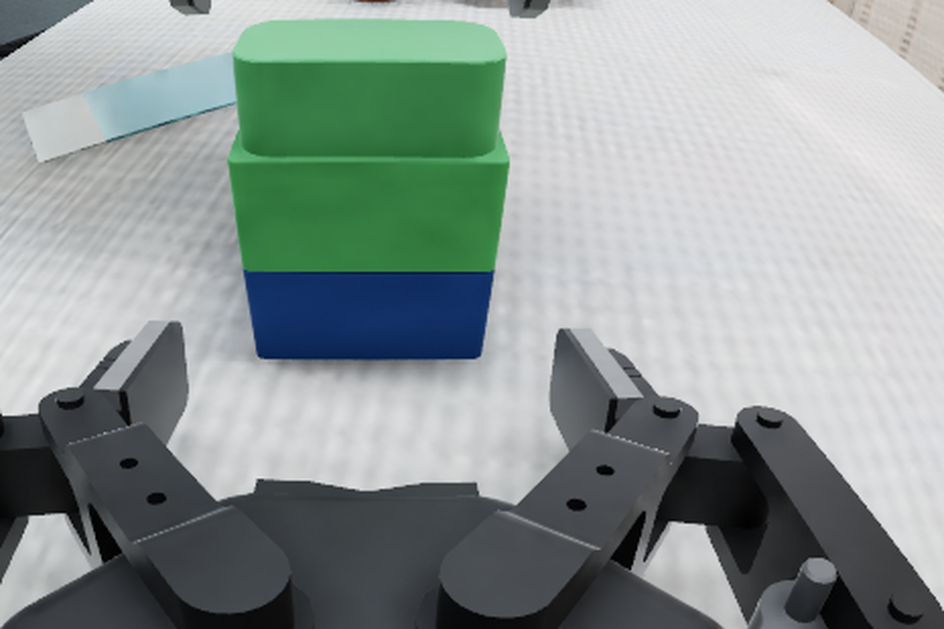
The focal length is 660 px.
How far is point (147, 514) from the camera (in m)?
0.068
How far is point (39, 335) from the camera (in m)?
0.182
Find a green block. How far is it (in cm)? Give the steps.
Pixel: (348, 167)
Endpoints: (231, 145), (505, 145)
Size in the image = 505 - 231 = 274 px
Real size ~ 6.3 cm
Depth = focal length * real size / size in the image = 660 * 6.3 / 274 = 15.2 cm
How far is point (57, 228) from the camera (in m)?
0.227
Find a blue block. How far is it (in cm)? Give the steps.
Pixel: (390, 331)
Endpoints: (250, 314), (486, 314)
Size in the image = 486 - 250 = 236 px
Real size ~ 6.2 cm
Depth = focal length * real size / size in the image = 660 * 6.2 / 236 = 17.3 cm
